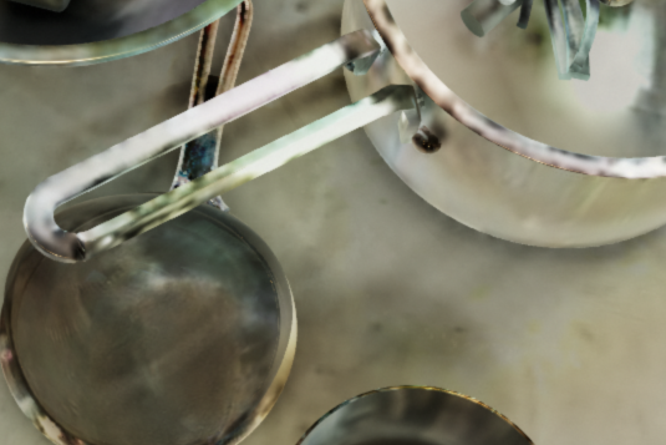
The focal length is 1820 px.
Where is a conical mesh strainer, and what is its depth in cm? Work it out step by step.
Location: (115, 355)
Edges: (27, 416), (286, 276)
Span in the image = √((286 − 27)² + (416 − 276)²) = 294 px
Physical span ≈ 10.3 cm
Depth = focal length × physical span / span in the image = 1820 × 10.3 / 294 = 63.8 cm
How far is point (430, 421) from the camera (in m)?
0.505
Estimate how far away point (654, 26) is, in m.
0.702
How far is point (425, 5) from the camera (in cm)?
69.5
